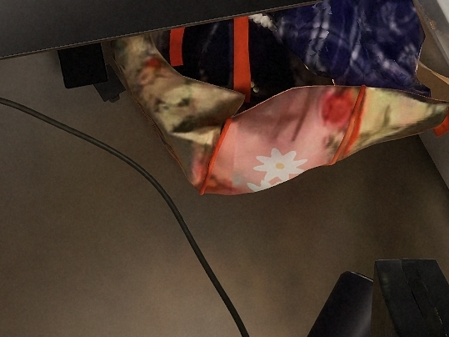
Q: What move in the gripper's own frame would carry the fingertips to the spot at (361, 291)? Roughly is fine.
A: Shift 0.01 m right, 0.04 m down and 0.09 m forward.
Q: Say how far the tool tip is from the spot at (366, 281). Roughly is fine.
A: I estimate 0.09 m.
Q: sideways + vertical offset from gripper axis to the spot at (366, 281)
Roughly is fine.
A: The sideways and vertical offset from the gripper's axis to the spot at (366, 281) is 0.01 m right and 0.03 m down.
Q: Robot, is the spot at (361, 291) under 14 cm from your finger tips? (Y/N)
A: Y
